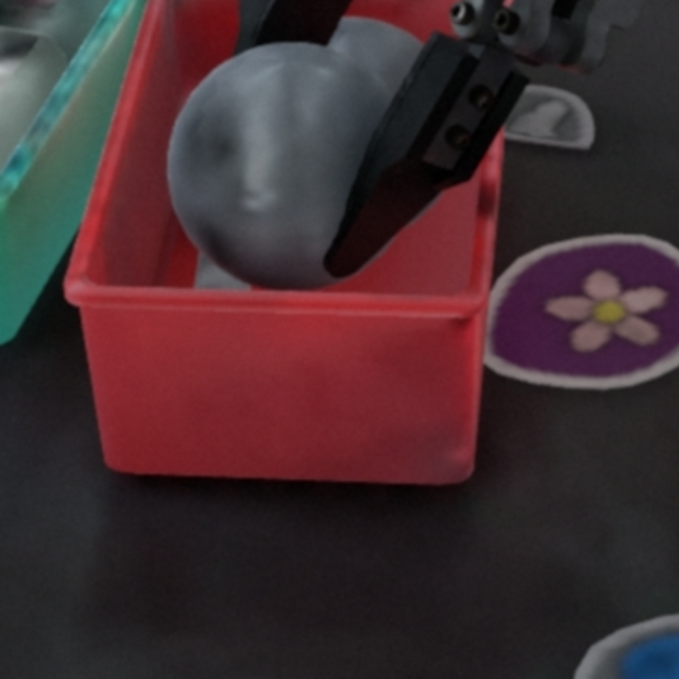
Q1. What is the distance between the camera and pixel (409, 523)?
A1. I'd estimate 65.4 centimeters.

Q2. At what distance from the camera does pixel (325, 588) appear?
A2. 63.8 centimeters.

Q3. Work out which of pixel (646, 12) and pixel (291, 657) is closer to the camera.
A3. Pixel (291, 657), by the look of it.

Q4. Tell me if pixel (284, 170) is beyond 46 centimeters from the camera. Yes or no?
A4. yes

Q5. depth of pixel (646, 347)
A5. Estimated at 69.9 centimeters.

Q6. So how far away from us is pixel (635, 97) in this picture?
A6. 78.9 centimeters, roughly.

